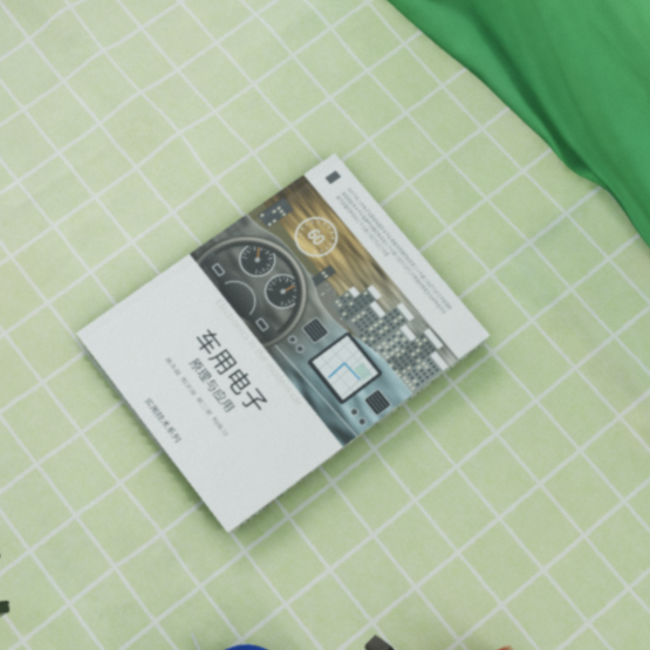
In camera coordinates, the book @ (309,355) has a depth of 4ft.
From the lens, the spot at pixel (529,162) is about 4ft away.
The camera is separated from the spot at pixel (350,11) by 4ft.
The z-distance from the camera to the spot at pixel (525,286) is 4ft.
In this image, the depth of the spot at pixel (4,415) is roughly 4ft.
